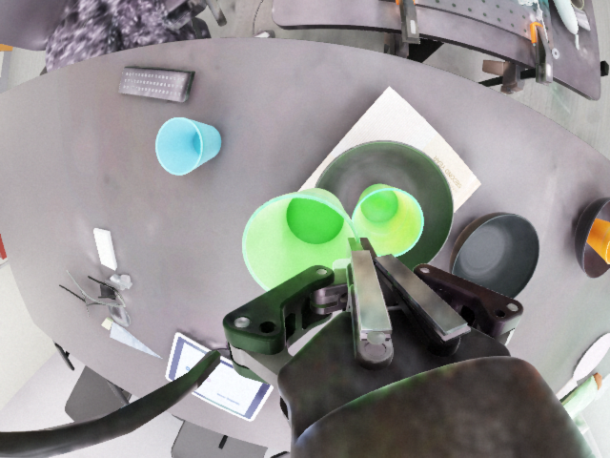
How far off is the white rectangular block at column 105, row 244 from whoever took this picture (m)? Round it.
0.49

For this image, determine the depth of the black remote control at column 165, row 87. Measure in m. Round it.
0.35

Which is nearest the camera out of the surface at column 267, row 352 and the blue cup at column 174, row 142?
surface at column 267, row 352

